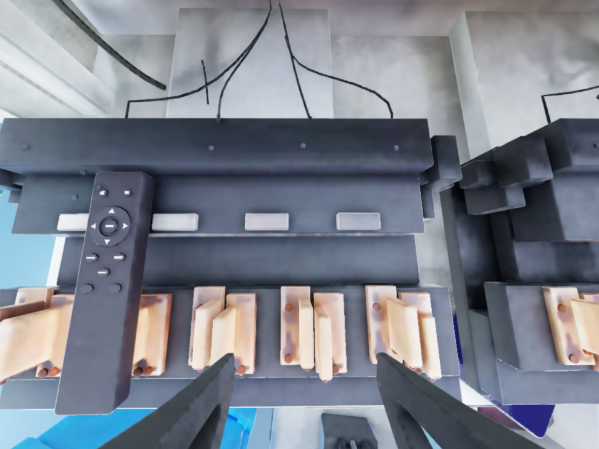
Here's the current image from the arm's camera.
Prompt: Farther one, the spot at [291, 361] or the spot at [260, 69]?
Response: The spot at [260, 69].

Prompt: Estimate depth: the spot at [151, 60].
Response: 28.7 cm.

Prompt: Give the 3D distance separating the bendy dark cable at [103, 44] and the spot at [379, 337].
Response: 40.9 cm.

Prompt: I want to know how far the spot at [586, 154] is from the spot at [565, 15].
Response: 35.6 cm.

Prompt: Which of the two, the bendy dark cable at [103, 44] or the spot at [586, 154], is further from the camera?
Response: The bendy dark cable at [103, 44].

Prompt: Estimate the camera's range to the spot at [565, 15].
Response: 28.5 cm.

Prompt: Does the spot at [340, 251] appear closer to the camera than the spot at [379, 337] in this picture? Return a boolean.
Response: False

